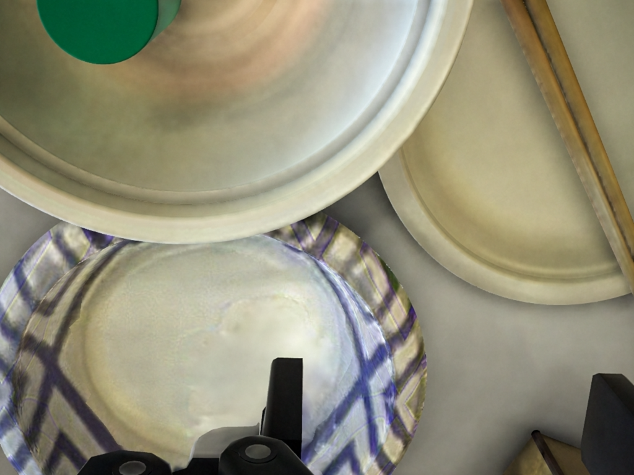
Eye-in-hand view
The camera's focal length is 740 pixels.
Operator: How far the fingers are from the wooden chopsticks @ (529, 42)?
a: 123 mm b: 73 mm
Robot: a
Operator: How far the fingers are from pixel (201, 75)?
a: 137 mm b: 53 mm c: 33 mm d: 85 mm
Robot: a
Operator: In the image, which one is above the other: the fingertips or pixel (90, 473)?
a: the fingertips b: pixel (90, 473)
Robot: a
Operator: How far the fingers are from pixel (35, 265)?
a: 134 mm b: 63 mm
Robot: a
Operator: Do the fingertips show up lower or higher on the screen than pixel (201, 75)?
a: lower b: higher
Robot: a
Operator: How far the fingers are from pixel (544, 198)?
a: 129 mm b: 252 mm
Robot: a
